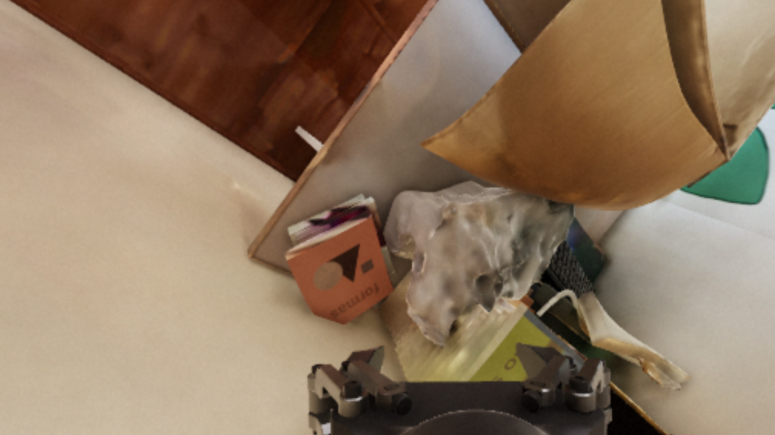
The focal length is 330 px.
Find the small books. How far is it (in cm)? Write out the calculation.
Location: (349, 283)
Edges: (321, 212), (366, 310)
Size in the image = sqrt((366 - 321)**2 + (310 - 212)**2) = 108 px
Physical size ~ 11.7 cm
Depth = focal length * physical size / size in the image = 330 * 11.7 / 108 = 35.7 cm
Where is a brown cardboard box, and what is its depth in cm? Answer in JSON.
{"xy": [575, 116], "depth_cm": 26.1}
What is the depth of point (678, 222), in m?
0.638
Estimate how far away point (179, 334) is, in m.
0.199
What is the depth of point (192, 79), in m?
0.788
